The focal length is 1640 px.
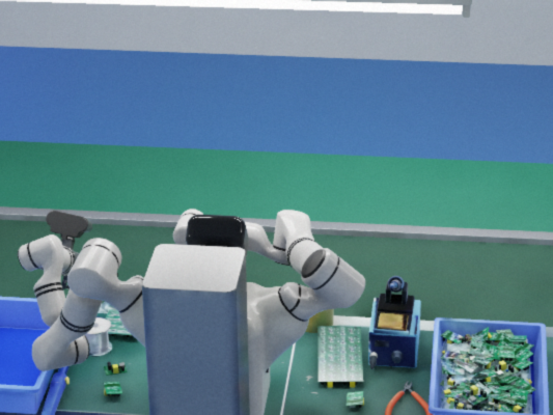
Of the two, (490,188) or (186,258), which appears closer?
(186,258)

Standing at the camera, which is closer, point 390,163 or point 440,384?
point 440,384

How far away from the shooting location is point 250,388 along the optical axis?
318.1cm

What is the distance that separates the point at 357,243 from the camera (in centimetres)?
420.1

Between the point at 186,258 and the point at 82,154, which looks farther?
the point at 82,154

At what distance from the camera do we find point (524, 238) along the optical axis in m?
4.181

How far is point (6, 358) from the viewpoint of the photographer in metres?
3.739

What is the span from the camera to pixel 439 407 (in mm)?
3554

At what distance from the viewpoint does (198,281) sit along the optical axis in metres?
2.922

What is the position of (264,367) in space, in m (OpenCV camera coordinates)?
(-0.024, 0.313, 3.203)

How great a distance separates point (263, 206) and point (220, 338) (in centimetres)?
143.3

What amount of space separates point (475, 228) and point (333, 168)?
49.8 cm

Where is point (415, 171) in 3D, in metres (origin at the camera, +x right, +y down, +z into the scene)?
(0.382, -0.098, 4.512)

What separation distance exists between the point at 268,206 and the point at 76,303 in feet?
3.891

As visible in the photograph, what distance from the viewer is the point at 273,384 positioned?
3644 mm

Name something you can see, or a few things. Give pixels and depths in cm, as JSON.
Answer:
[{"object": "blue desoldering pump", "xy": [57, 378], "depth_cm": 361.4}, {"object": "soldering equipment", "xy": [386, 324], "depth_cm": 366.2}, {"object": "soldering iron holder", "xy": [392, 302], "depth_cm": 373.4}, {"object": "orange handled pliers", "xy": [420, 400], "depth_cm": 356.7}]

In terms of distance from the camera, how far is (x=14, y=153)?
4639 millimetres

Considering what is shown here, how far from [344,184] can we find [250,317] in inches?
53.71
